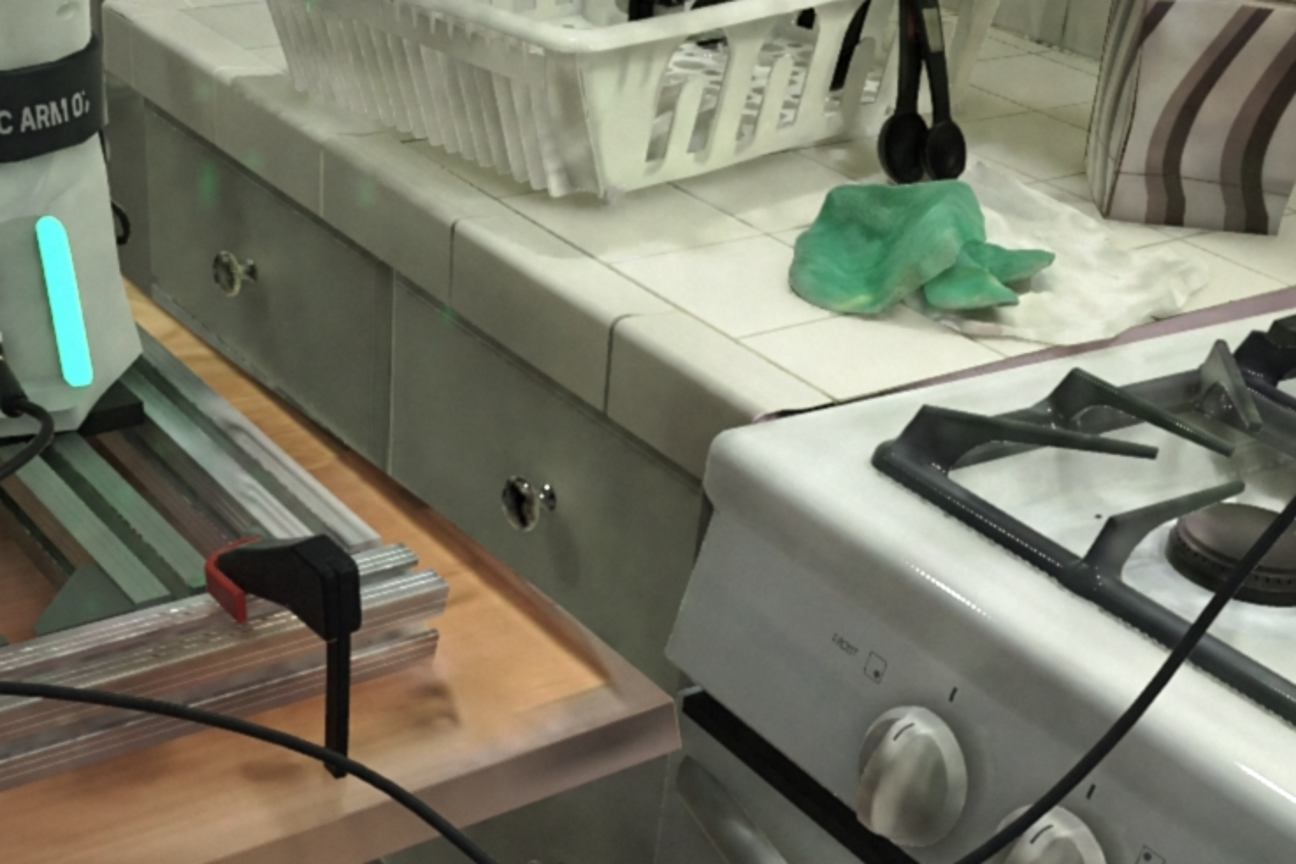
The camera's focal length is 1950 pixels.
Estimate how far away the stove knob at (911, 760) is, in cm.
76.6
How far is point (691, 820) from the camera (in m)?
0.922
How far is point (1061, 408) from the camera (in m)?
0.906
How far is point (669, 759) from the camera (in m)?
0.927
